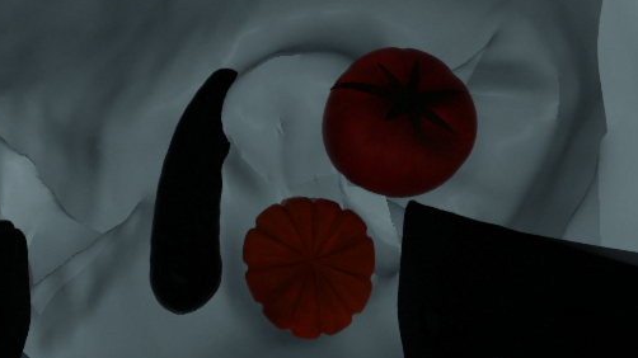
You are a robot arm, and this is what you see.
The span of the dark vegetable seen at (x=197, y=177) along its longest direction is 12.2 cm.
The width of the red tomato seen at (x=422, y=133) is 7.4 cm.
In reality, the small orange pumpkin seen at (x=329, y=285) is 6.1 cm wide.
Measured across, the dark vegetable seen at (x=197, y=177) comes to 3.4 cm.
